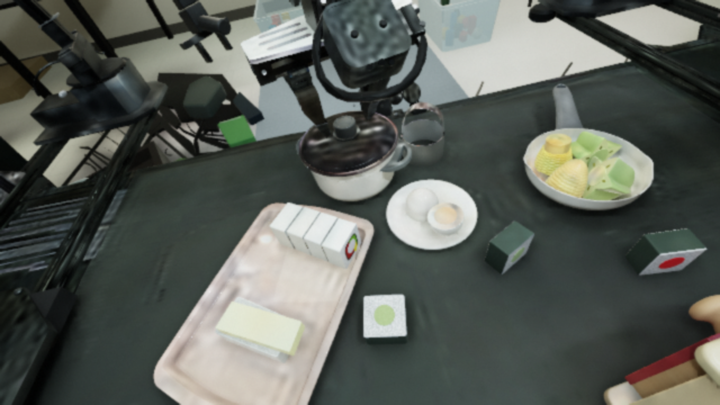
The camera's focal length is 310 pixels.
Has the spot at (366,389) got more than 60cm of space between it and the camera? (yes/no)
No

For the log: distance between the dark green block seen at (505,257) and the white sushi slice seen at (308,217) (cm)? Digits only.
19.8

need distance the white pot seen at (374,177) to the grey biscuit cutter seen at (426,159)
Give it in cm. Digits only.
9.1

